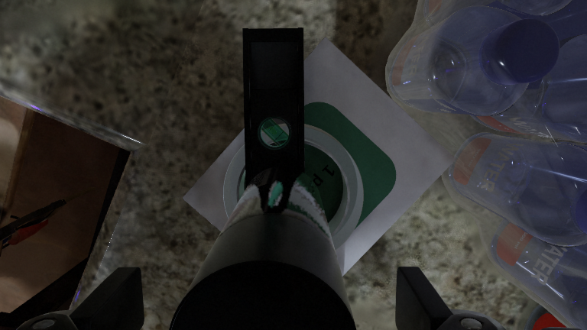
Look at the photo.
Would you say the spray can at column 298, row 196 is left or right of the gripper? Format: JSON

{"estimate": "right"}

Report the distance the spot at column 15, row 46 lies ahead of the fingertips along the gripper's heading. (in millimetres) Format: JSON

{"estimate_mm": 243}

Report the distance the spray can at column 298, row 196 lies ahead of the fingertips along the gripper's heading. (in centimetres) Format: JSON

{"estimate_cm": 4.1}

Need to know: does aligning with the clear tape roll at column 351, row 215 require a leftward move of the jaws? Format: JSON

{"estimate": false}

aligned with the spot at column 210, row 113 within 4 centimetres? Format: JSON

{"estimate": false}

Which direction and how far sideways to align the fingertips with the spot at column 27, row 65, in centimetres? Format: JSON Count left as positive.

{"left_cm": 22.9}

